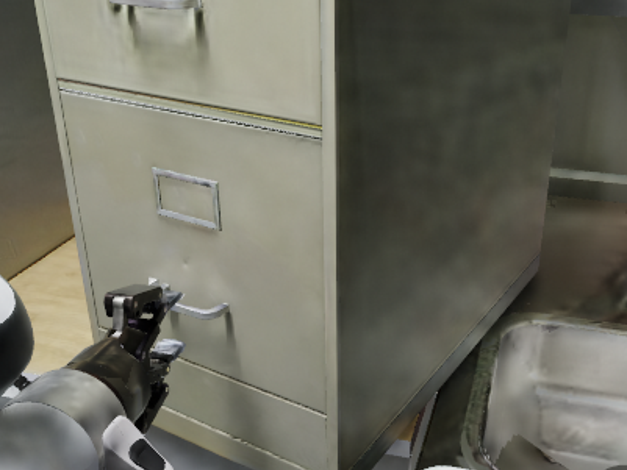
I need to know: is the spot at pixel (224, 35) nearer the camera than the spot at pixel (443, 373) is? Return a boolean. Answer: True
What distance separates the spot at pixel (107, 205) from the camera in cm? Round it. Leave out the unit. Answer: 85
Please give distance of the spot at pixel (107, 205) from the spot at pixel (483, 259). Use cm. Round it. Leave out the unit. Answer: 53
